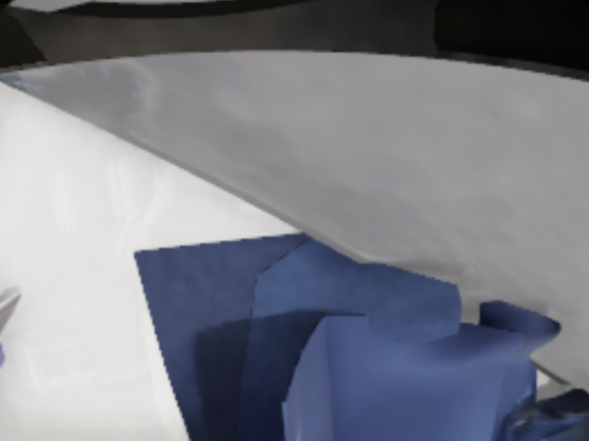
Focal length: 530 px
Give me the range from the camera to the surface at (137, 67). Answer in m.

0.121

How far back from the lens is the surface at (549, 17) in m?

0.016

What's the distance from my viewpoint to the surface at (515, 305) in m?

0.164

